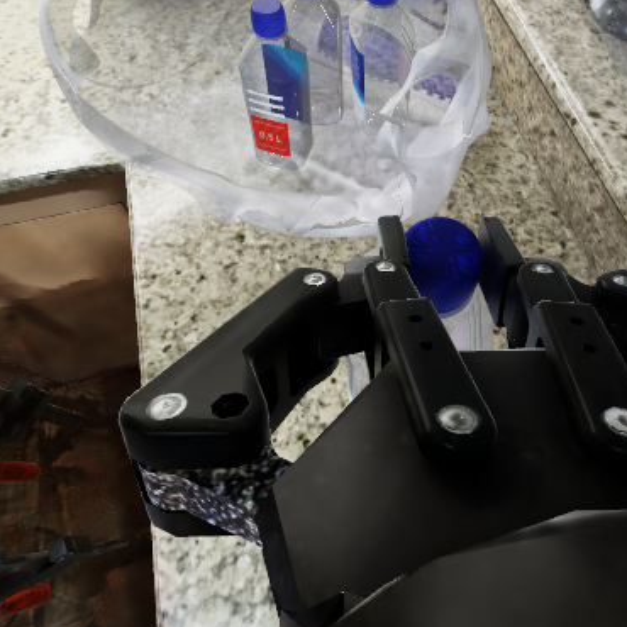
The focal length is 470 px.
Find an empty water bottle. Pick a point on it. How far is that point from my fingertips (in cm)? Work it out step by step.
Where the fingertips would meet: at (436, 241), depth ≈ 16.9 cm
Empty water bottle: at (283, 124), depth ≈ 48.5 cm
Forward = object depth - fingertip depth = 48.5 - 16.9 = 31.6 cm
Right of the fingertips ≈ -11.7 cm
Down from the fingertips ≈ -13.9 cm
Straight-line distance = √(forward² + right² + down²) = √(31.6² + (-11.7)² + (-13.9)²) = 36.5 cm
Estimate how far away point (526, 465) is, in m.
0.071
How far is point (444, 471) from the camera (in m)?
0.070
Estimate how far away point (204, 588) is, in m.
0.371
